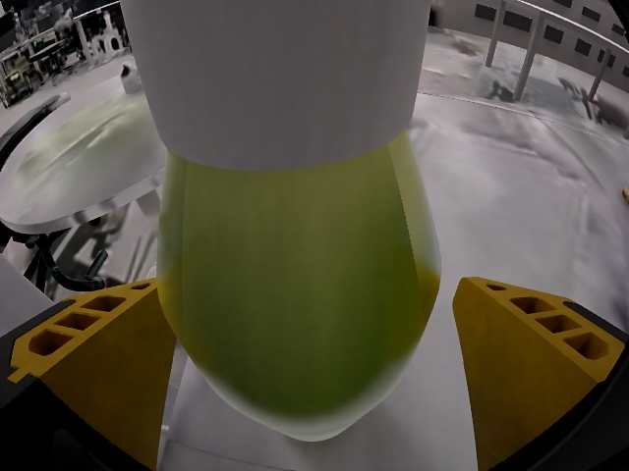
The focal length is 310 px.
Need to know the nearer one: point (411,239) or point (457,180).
point (411,239)
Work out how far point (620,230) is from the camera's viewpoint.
approx. 279 mm
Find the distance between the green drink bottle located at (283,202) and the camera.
approx. 29 mm
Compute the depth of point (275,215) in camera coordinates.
approx. 30 mm
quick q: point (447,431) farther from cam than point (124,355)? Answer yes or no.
yes
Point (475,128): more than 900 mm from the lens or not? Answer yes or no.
no
